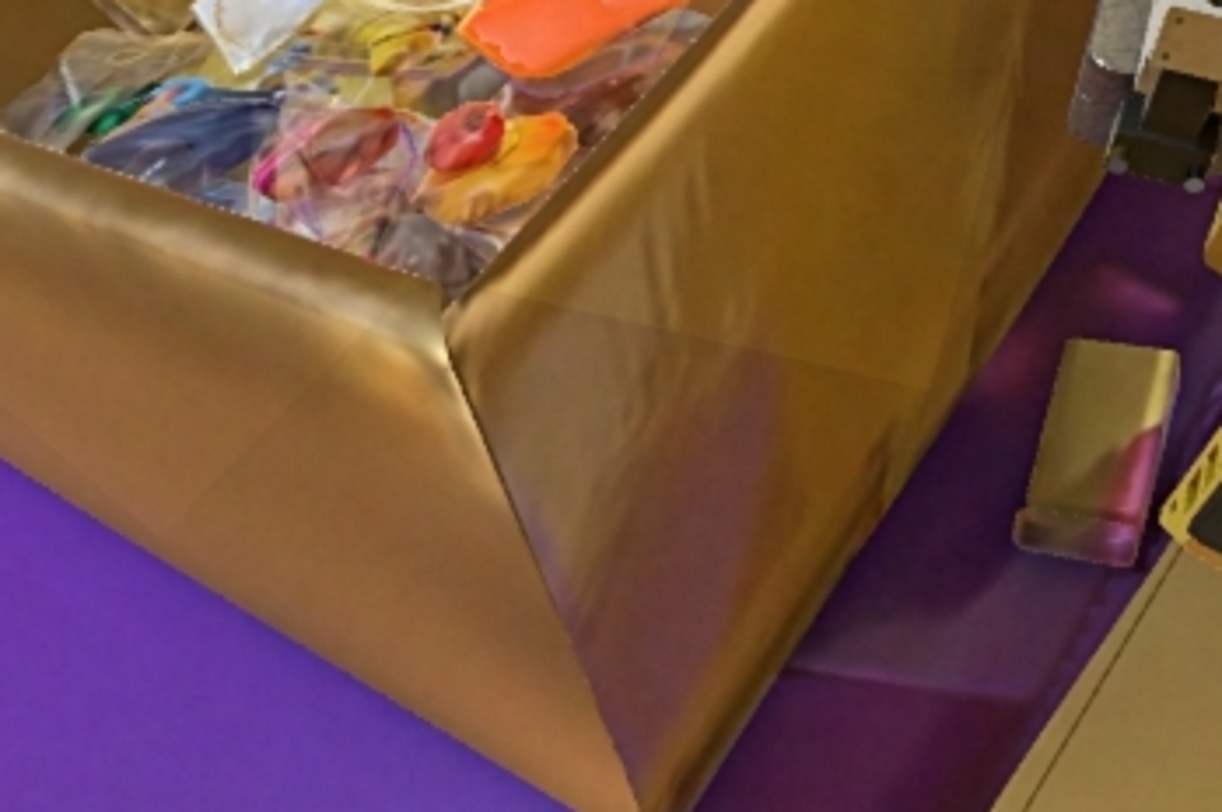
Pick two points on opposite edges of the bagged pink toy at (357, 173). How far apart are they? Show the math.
Real size ≈ 5.0 cm
Opposite edges: (266, 143), (426, 197)
Size in pixels = sqrt((426 - 266)^2 + (197 - 143)^2) = 169 px
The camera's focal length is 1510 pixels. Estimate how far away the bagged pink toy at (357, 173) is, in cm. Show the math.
Distance from the camera = focal length * real size / size in pixels = 1510 * 5.0 / 169 = 44.7 cm
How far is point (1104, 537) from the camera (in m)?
0.410
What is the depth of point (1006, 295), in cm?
47.0
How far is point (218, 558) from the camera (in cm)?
44.0
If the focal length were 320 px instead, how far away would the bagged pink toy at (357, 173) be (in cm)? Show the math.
Distance from the camera = focal length * real size / size in pixels = 320 * 5.0 / 169 = 9.5 cm
